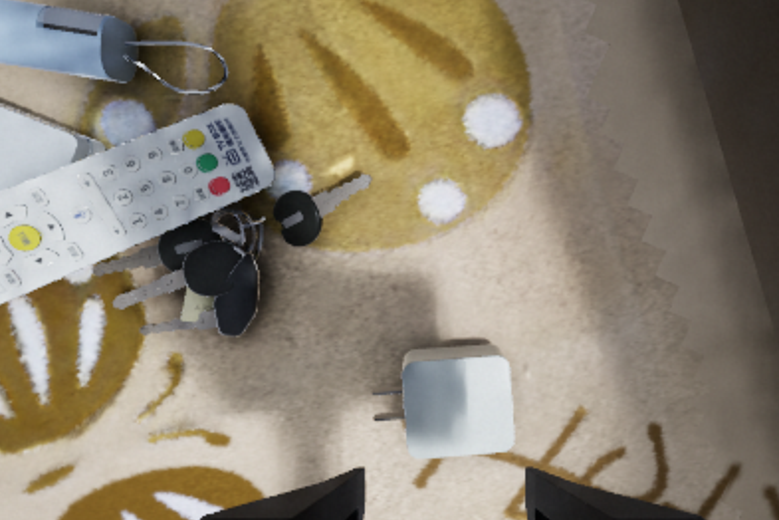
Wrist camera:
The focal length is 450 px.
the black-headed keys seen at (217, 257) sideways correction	left 11.1 cm
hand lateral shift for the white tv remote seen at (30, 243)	left 17.7 cm
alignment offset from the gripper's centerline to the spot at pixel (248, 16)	left 9.6 cm; up 19.3 cm
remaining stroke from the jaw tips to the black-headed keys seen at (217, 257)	6.7 cm
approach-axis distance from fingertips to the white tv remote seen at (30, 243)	4.0 cm
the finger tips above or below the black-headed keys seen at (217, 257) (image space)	below
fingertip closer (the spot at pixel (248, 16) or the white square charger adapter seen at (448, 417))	the white square charger adapter seen at (448, 417)
